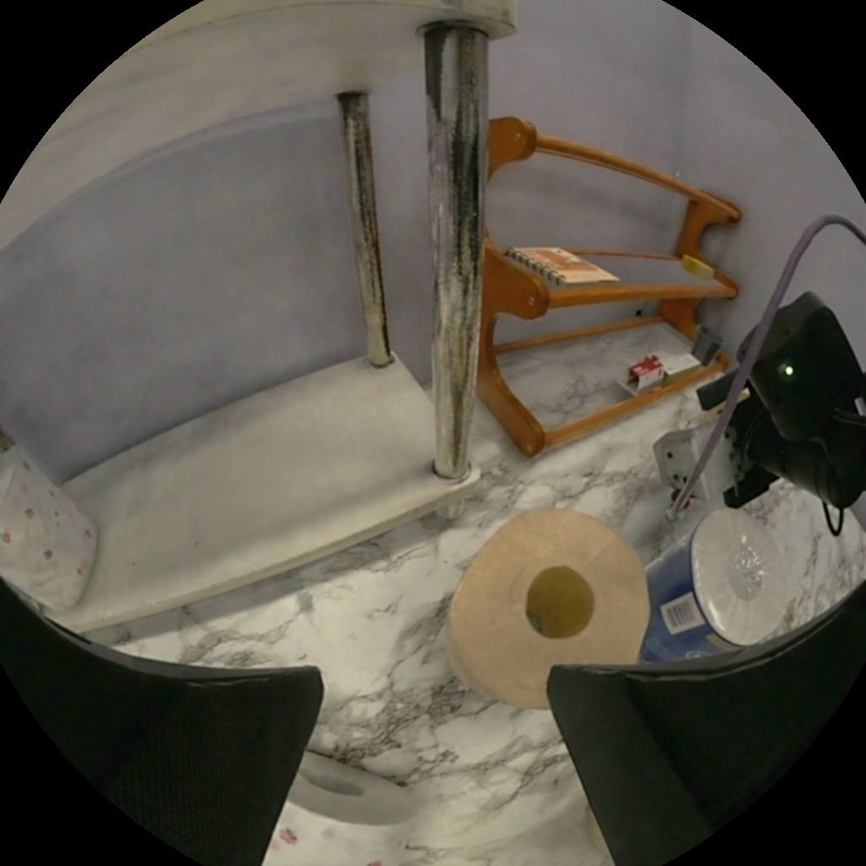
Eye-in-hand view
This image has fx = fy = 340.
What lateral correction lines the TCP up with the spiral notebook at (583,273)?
Right: 149 mm.

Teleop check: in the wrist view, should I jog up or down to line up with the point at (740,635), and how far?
Down: 64 mm.

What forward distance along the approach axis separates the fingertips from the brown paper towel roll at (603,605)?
About 65 mm.

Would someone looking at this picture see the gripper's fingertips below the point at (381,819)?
No.

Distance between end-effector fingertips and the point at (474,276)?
About 149 mm.

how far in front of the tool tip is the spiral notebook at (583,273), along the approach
About 241 mm.

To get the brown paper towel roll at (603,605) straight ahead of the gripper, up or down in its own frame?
Down.

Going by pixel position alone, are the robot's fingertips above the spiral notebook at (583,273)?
No.

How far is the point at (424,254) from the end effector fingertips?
About 367 mm.

